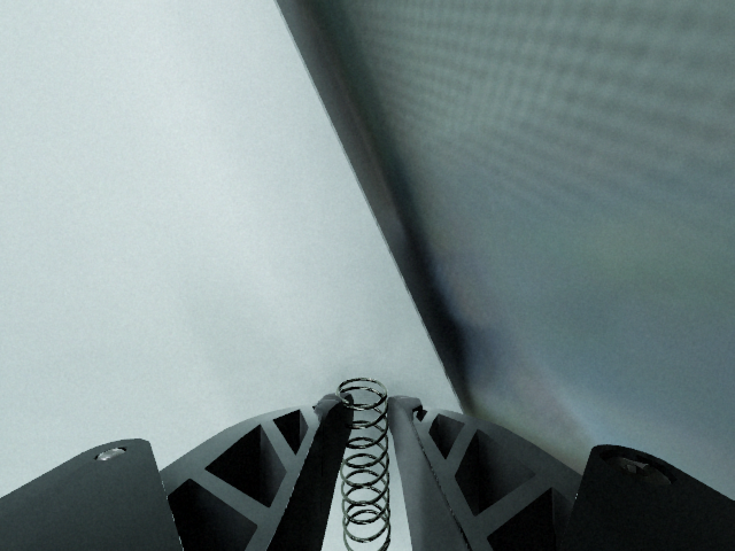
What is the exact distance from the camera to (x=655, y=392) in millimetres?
60

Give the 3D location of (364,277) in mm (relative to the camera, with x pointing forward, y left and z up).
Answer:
(108, 1, -1)

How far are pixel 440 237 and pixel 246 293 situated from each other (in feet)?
0.258

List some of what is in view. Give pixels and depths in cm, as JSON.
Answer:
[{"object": "metal spring", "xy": [373, 390], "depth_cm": 8.9}]

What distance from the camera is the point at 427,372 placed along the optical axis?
114 mm

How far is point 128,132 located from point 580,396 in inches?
6.57

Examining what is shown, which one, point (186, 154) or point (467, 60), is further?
point (186, 154)

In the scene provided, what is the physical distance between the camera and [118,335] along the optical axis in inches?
4.18

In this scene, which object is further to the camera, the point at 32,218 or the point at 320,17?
the point at 320,17

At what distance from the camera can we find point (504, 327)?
93mm

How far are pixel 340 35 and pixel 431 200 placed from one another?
8.2 cm

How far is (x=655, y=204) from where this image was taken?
5.2cm

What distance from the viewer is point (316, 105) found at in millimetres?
100

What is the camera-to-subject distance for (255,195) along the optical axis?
0.103 m

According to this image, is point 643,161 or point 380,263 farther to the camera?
point 380,263

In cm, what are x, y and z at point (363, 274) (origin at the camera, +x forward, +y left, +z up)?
(10.8, 0.2, 0.0)

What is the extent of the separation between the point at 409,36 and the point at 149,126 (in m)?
0.094

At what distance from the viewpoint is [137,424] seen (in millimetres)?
111
